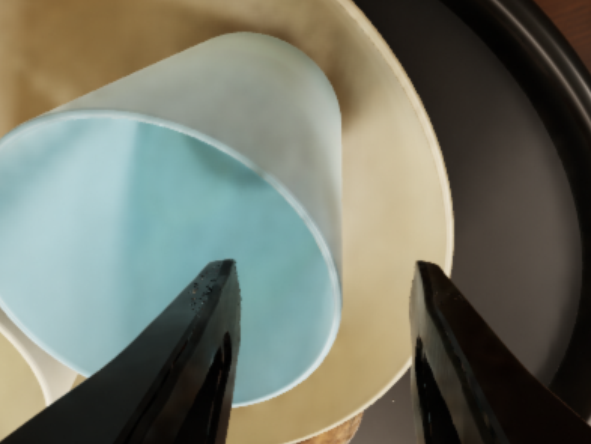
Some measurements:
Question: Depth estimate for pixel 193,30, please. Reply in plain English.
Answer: Somewhere near 162 millimetres.

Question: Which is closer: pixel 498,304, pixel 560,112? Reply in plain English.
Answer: Pixel 560,112 is closest.

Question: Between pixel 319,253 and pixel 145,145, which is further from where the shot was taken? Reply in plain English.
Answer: I'd go with pixel 145,145.

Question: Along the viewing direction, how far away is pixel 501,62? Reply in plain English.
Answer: The camera is 158 millimetres from pixel 501,62.

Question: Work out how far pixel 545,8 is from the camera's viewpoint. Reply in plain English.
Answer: 147 millimetres, roughly.

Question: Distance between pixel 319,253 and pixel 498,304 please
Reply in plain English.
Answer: Around 109 millimetres, point to point.

